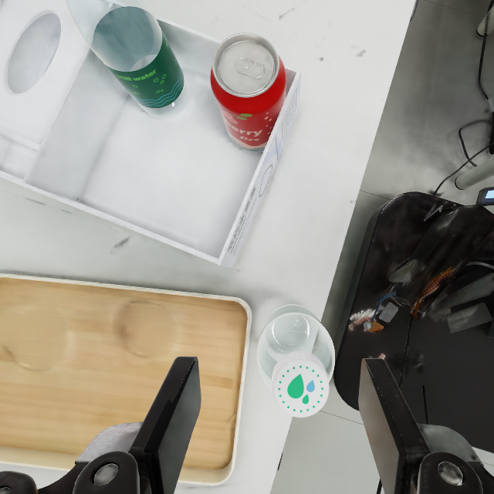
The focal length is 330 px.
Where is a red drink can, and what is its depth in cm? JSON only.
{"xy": [252, 98], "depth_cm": 26.9}
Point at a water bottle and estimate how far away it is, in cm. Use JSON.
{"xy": [110, 38], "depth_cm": 25.2}
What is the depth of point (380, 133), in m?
0.933
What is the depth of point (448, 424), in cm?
72.8
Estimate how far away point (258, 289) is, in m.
0.370
